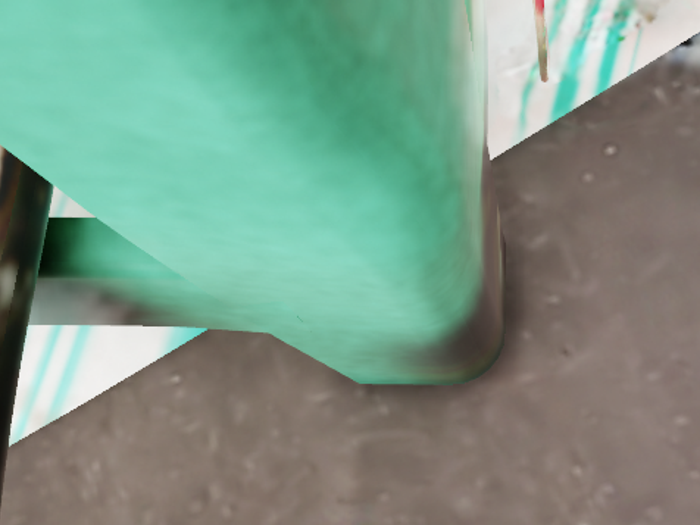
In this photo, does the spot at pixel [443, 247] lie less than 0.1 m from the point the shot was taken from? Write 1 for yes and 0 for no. 0
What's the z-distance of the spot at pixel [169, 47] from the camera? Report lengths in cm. 14
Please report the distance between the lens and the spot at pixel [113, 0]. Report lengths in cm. 13
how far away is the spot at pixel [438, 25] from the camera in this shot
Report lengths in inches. 8
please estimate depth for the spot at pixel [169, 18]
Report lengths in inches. 5
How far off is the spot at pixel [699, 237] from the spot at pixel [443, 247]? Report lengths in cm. 18
